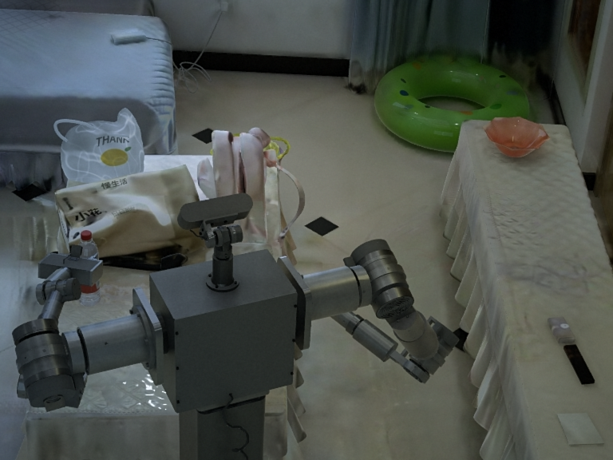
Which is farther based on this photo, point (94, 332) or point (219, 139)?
point (219, 139)

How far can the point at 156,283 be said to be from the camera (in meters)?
2.59

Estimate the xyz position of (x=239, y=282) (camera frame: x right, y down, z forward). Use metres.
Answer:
(-0.141, 0.111, 2.607)

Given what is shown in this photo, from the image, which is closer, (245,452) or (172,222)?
(245,452)

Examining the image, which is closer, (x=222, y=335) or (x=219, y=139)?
(x=222, y=335)

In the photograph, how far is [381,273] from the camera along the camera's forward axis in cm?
274.9

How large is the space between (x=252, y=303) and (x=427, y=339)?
0.55 meters

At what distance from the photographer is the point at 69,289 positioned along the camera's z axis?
3079 millimetres

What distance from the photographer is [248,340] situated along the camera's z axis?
8.548 ft

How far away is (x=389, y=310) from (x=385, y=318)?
3.4 cm

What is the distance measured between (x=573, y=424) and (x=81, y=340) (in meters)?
1.35

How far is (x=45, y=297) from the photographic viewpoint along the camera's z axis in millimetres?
3102

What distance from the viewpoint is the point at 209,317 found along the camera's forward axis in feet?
8.29

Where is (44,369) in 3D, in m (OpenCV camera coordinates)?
(-0.524, 0.278, 2.464)

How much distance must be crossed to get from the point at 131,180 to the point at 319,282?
4.355 feet

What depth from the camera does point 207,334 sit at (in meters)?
2.55

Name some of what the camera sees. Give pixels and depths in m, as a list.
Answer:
- translucent plastic bag (93, 140): 3.966 m
- small grey block (559, 333): 3.464 m
- orange dish (502, 135): 4.382 m
- white card (580, 433): 3.157 m
- black rectangular bar (577, 358): 3.384 m
- whitish rectangular block (124, 37): 4.933 m

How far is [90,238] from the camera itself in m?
3.37
